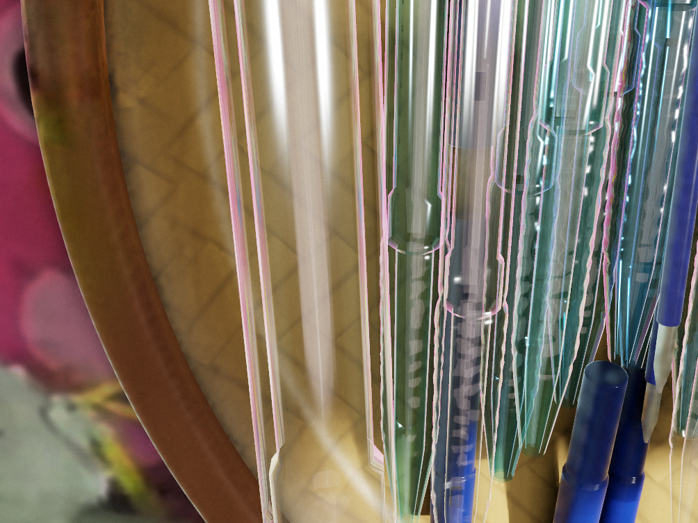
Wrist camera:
**Question:** How far are the spot at pixel (201, 212) and the clear pen barrel at pixel (550, 195) from each other (cm)? Format: JSON
**Answer:** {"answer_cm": 5.0}

**Question:** How far are the blue cylinder at pixel (585, 453) and the spot at pixel (106, 464) from each other (cm)? Format: JSON
**Answer:** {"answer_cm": 8.1}

**Question:** How far are the spot at pixel (115, 108) and the blue ink cartridge at pixel (680, 253) from each other (cm)? Format: JSON
**Answer:** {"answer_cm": 7.7}

**Question:** How far are the spot at pixel (115, 17) and the spot at pixel (648, 496) from each other (cm)? Format: JSON
**Answer:** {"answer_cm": 11.8}

**Question:** How far are the spot at pixel (74, 180) and the spot at pixel (69, 446) from each other (cm)? Format: JSON
**Answer:** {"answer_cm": 5.8}

